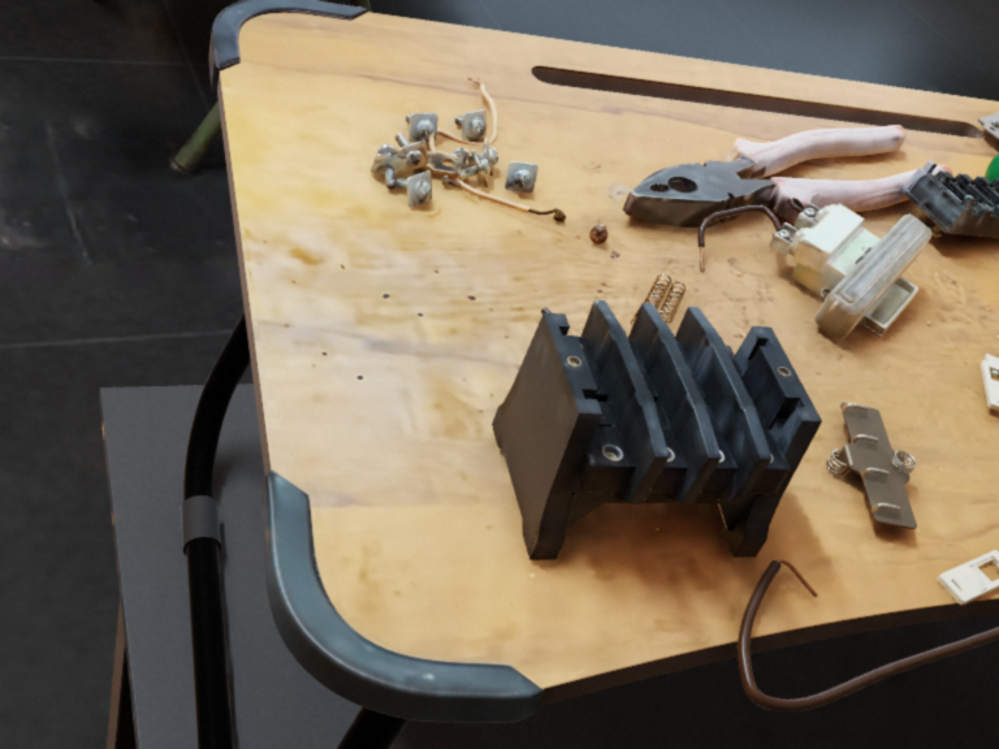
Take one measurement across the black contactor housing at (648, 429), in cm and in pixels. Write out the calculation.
True span ≈ 10.6 cm
Opposite edges: (493, 431), (819, 427)
Apparent span = √((819 - 493)² + (431 - 427)²) = 326 px
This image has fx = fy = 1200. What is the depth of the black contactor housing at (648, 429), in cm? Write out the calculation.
Distance from the camera = focal length × true span / apparent span = 1200 × 10.6 / 326 = 39.0 cm
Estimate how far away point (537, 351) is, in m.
0.371
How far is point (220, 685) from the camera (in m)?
0.603
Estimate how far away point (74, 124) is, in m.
1.638
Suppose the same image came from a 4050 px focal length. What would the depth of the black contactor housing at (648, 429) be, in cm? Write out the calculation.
Distance from the camera = focal length × true span / apparent span = 4050 × 10.6 / 326 = 131.7 cm
